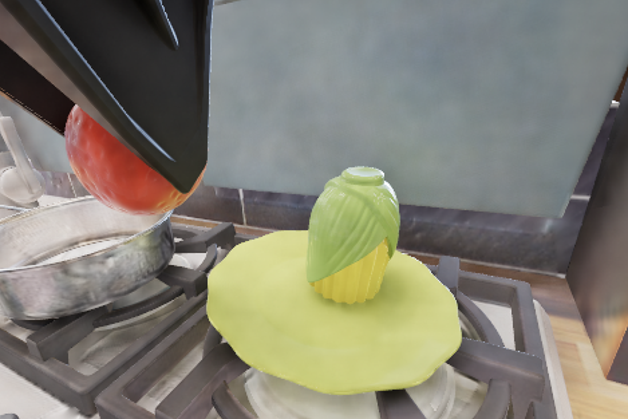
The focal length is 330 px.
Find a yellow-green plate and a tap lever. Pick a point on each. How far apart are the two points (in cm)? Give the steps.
Yellow-green plate: pixel (301, 350), depth: about 10.8 cm
Tap lever: pixel (27, 188), depth: about 32.5 cm
Difference across the image: about 27.2 cm
Depth difference = 32.5 - 10.8 = 21.7 cm
Distance = sqrt(difference across the image^2 + depth difference^2) = sqrt(27.2^2 + 21.7^2) = 34.8 cm
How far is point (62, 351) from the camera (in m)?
0.138
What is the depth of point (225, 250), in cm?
23.3
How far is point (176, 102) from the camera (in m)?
0.079
